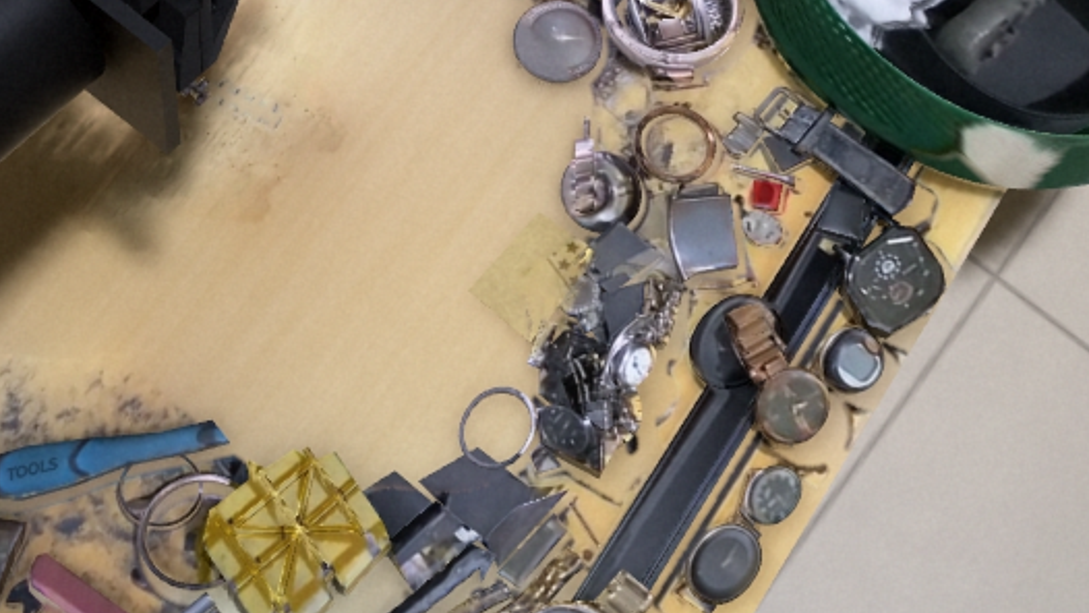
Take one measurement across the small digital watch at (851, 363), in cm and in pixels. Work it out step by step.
Actual size ≈ 2.8 cm
Endpoints: (828, 339), (873, 385)
Size in the image = √((873 − 828)² + (385 − 339)²) = 64 px
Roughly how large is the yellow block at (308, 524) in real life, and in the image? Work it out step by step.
Actual size ≈ 6.0 cm
Endpoints: (226, 579), (359, 490)
Size in the image = √((359 − 226)² + (579 − 490)²) = 160 px
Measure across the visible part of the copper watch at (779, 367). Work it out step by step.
Actual size ≈ 6.3 cm
Endpoints: (761, 306), (803, 443)
Size in the image = √((803 − 761)² + (443 − 306)²) = 143 px
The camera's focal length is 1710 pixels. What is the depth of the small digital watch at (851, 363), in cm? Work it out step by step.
Distance = focal length × actual size / size in the image = 1710 × 2.8 / 64 = 74.8 cm
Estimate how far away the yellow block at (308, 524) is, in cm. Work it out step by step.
Distance = focal length × actual size / size in the image = 1710 × 6.0 / 160 = 64.1 cm
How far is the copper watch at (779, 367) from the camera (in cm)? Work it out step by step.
Distance = focal length × actual size / size in the image = 1710 × 6.3 / 143 = 75.3 cm
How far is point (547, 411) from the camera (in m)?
0.719
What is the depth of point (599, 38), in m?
0.772
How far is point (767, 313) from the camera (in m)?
0.752
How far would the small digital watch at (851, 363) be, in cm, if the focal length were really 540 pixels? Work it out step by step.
Distance = focal length × actual size / size in the image = 540 × 2.8 / 64 = 23.6 cm
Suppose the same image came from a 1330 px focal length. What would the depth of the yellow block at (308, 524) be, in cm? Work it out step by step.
Distance = focal length × actual size / size in the image = 1330 × 6.0 / 160 = 49.9 cm
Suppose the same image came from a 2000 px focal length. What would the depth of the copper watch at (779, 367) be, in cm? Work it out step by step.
Distance = focal length × actual size / size in the image = 2000 × 6.3 / 143 = 88.1 cm
